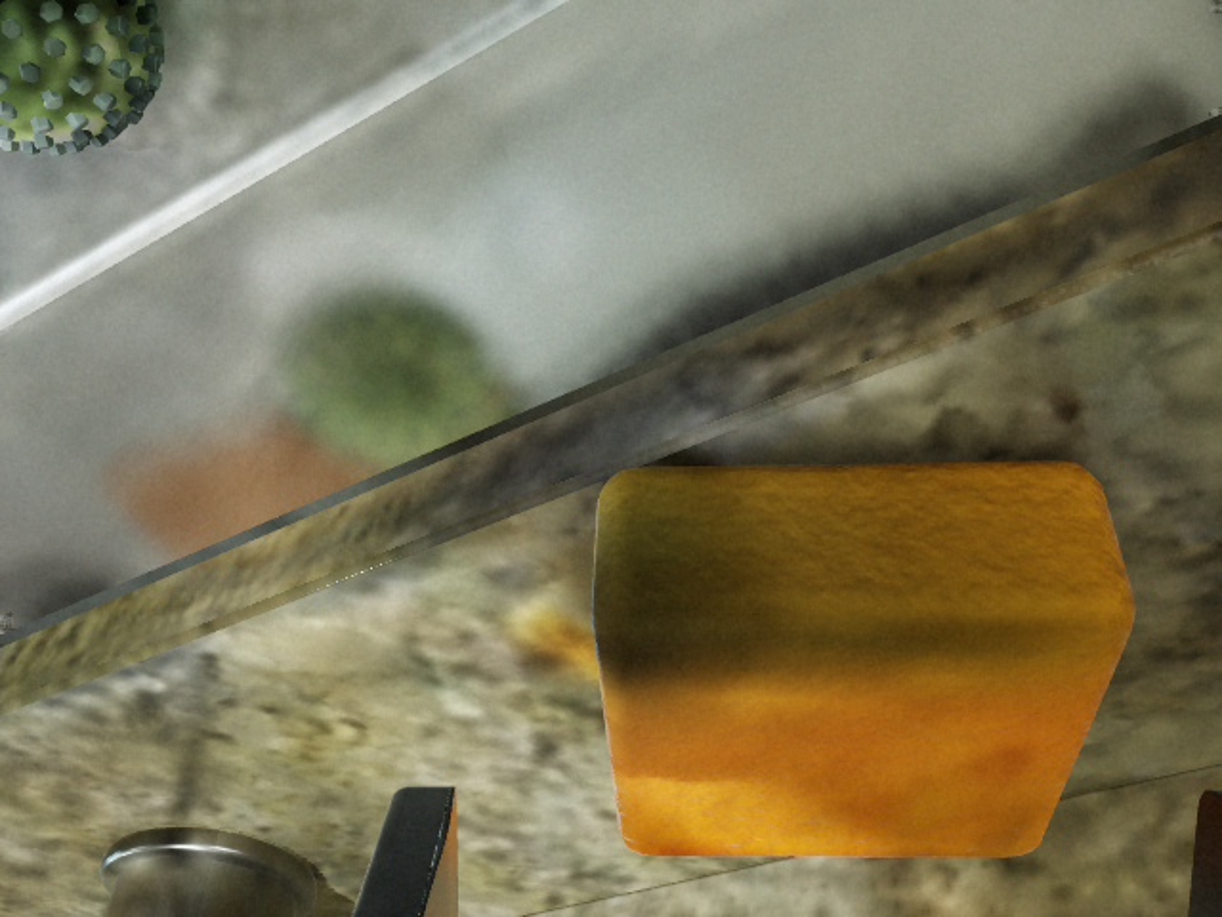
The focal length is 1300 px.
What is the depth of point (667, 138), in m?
0.235
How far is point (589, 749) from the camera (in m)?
0.253
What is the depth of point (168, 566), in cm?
24.5
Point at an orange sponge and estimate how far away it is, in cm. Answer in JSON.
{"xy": [955, 692], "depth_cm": 18.0}
